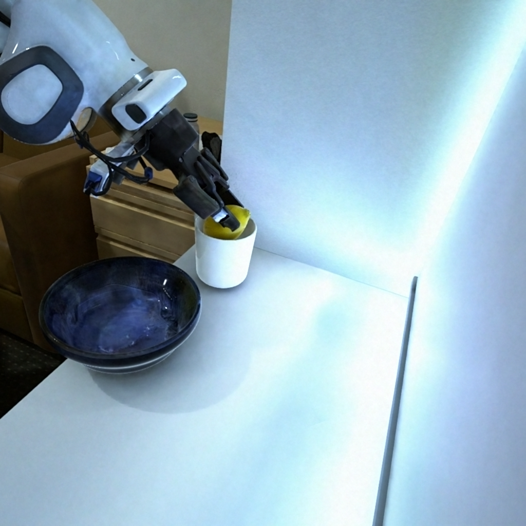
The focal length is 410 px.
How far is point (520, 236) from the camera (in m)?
0.246
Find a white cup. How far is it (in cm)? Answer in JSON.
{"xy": [222, 263], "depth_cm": 59.1}
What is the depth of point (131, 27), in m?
1.629
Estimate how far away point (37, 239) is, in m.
1.110
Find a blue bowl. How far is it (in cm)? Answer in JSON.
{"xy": [93, 298], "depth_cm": 54.3}
